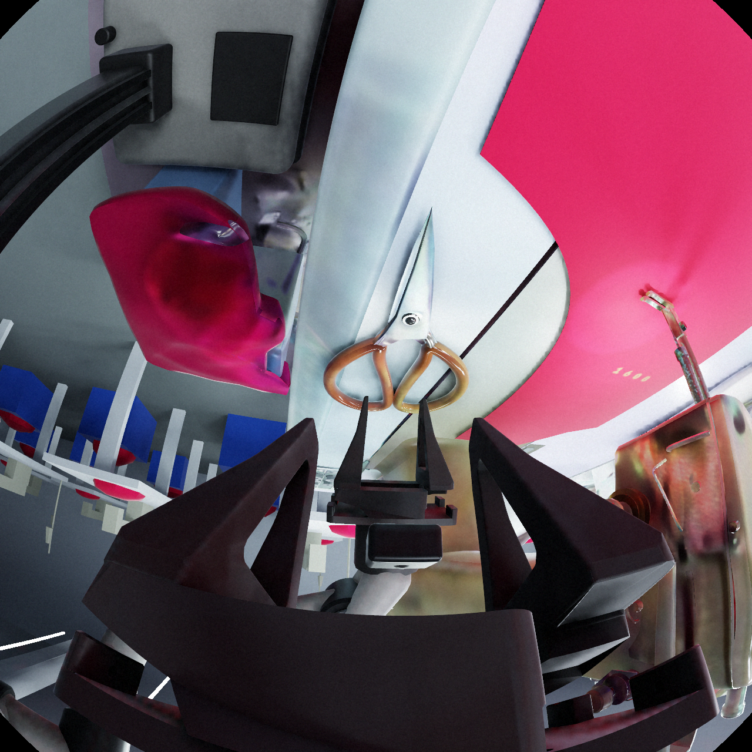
### find the forward offset of the orange handled scissors @ (419, 298) from the fingertips along the approach axis
A. 0.154m B. 0.098m C. 0.243m
B.

### Please report the distance between the fingertips and the point at (547, 37).
A. 0.156m B. 0.039m C. 0.079m
A.

### Determine the axial distance between the fingertips and the point at (398, 194).
A. 0.117m B. 0.178m C. 0.272m D. 0.076m
D.

### would 0.3m of forward travel leave the gripper short of the point at (466, 510)
A. No B. Yes
A.

